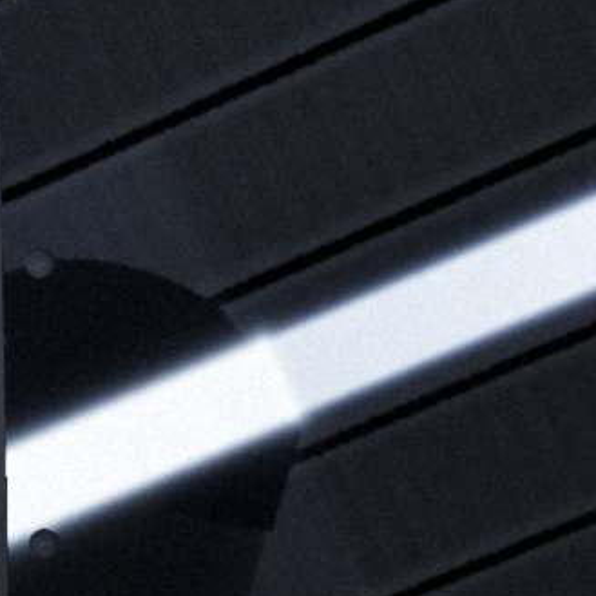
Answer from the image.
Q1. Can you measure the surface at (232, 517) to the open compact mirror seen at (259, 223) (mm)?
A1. 23 millimetres

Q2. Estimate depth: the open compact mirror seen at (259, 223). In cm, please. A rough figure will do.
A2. 11 centimetres

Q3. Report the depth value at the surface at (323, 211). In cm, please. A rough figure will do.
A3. 11 centimetres

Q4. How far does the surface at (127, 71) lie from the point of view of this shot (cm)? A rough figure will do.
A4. 11 centimetres

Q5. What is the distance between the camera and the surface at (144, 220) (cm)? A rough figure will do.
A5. 11 centimetres

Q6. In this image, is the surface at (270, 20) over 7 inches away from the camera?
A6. no

